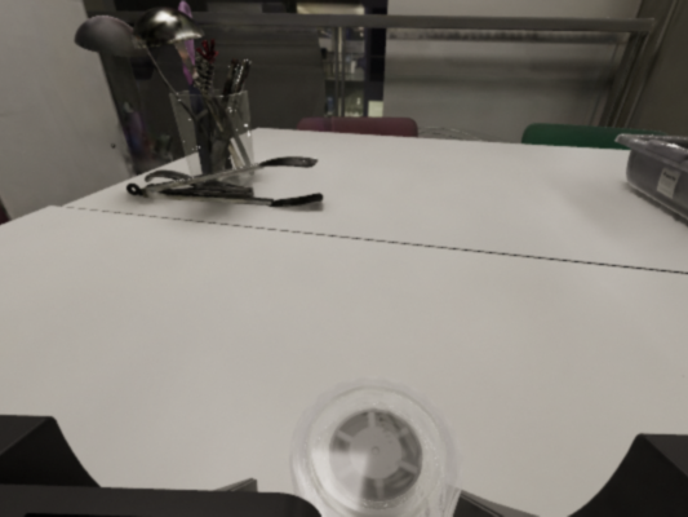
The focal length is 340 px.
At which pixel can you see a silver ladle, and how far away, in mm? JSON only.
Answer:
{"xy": [160, 22], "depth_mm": 421}

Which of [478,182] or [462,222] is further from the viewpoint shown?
[478,182]

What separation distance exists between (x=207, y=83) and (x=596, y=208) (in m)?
0.70

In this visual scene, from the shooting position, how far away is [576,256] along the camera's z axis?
17.56 inches

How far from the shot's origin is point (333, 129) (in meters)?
1.28

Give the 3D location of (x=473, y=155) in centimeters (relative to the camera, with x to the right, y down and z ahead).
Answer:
(35.1, -27.8, 91.3)

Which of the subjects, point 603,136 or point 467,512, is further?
point 603,136

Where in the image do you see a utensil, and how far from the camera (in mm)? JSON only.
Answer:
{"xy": [230, 91], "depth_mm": 630}

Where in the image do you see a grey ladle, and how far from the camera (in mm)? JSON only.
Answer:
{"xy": [100, 27], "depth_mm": 478}

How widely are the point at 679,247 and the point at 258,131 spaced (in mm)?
1108

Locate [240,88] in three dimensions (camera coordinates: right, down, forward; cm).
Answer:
(-18.5, -30.6, 62.6)

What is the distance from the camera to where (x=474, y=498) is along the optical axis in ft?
0.35

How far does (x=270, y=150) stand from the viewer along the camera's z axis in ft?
3.06

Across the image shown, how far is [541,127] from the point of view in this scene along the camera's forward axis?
1.19 metres

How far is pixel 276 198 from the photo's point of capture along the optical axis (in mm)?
624

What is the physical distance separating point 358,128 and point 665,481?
52.63 inches

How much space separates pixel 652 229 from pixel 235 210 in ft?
2.19

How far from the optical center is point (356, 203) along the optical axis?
1.986 ft

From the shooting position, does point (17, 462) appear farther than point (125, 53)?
No

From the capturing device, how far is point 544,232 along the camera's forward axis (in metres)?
0.51
